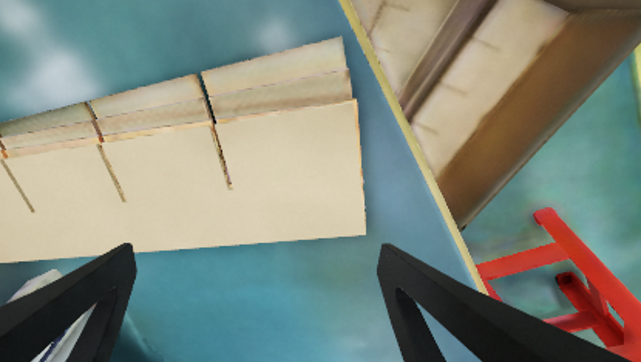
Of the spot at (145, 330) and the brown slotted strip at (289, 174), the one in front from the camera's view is the brown slotted strip at (289, 174).
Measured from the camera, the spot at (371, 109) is 19 cm away.
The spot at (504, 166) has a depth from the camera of 55 cm.
